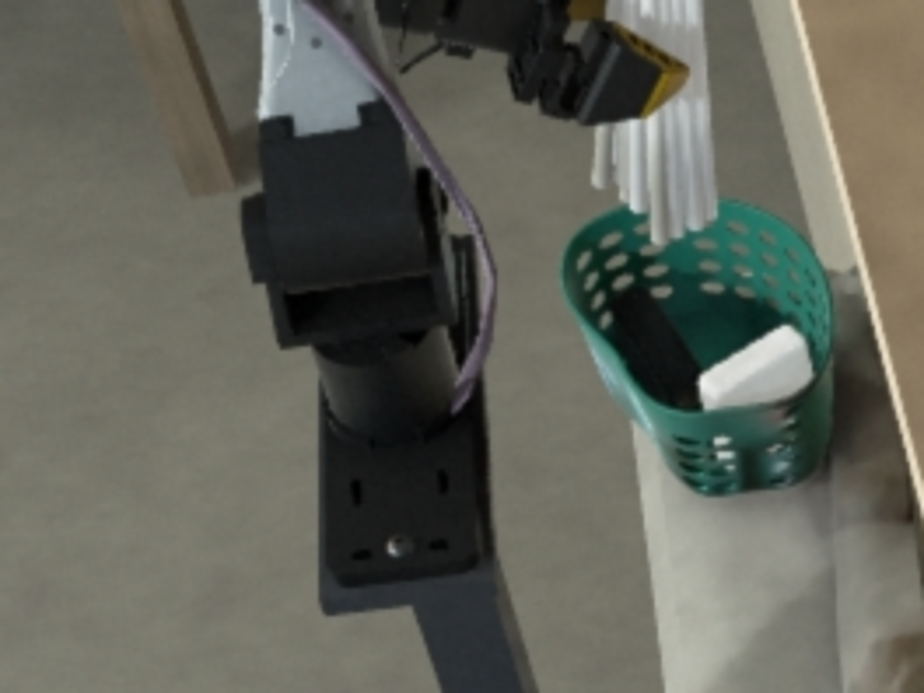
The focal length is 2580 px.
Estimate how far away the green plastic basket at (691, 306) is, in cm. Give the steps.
Real size ≈ 16.6 cm
Edges: (612, 393), (829, 285)
Apparent size = sqrt((829 - 612)^2 + (393 - 285)^2) = 242 px
Distance from the camera = focal length * real size / apparent size = 2580 * 16.6 / 242 = 177.0 cm
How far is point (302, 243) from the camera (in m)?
1.141
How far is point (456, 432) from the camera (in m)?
1.195
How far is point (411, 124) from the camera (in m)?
1.134
